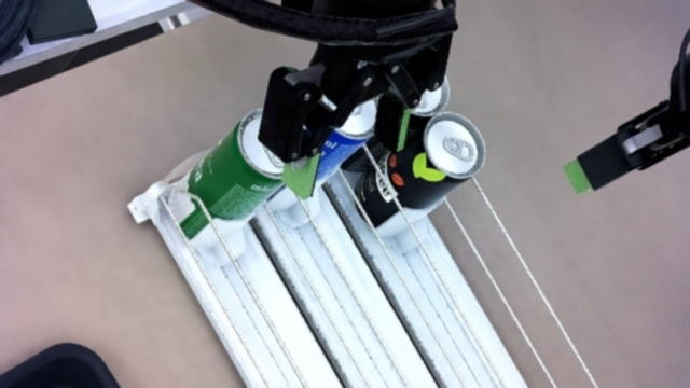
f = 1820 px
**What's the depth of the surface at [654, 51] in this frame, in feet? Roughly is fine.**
5

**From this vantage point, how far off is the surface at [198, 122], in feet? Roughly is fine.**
5

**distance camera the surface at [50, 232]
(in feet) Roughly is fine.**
4

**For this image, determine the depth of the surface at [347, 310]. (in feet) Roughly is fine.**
5

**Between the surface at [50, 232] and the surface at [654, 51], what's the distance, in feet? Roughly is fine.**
2

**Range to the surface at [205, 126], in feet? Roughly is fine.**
5

